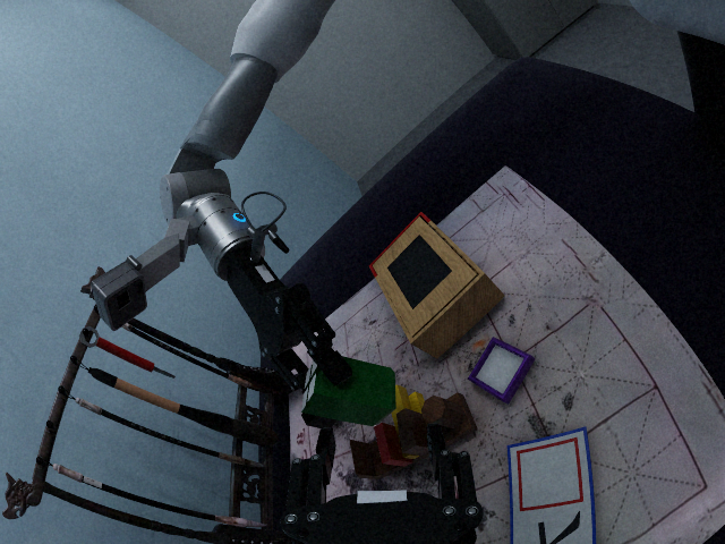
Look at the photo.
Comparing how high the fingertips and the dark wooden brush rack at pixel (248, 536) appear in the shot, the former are higher.
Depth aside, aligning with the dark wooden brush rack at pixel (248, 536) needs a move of 0.152 metres to the left and 0.244 metres down.
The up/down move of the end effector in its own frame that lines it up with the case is 0.015 metres up.
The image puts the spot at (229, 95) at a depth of 0.310 metres.
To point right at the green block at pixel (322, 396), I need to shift 0.041 metres to the left and 0.004 metres up.
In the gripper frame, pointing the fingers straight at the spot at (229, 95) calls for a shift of 0.162 metres to the left and 0.254 metres up.
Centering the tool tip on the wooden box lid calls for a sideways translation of 0.058 metres to the right.
